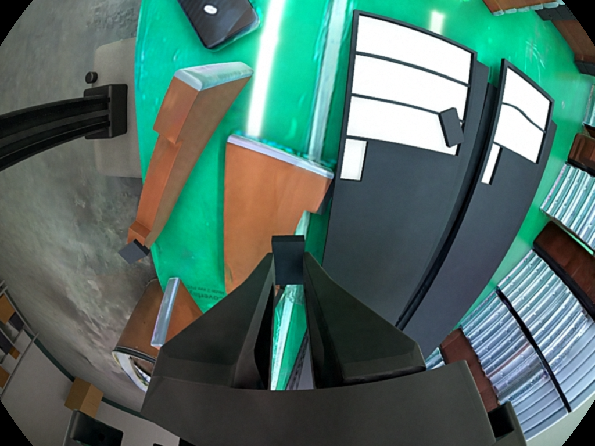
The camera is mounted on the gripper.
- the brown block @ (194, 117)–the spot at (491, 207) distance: 25.1 cm
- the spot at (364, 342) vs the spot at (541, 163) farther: the spot at (541, 163)
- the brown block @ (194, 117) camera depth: 10.0 cm
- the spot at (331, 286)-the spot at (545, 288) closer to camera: the spot at (331, 286)
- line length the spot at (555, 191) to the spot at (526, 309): 16.1 cm
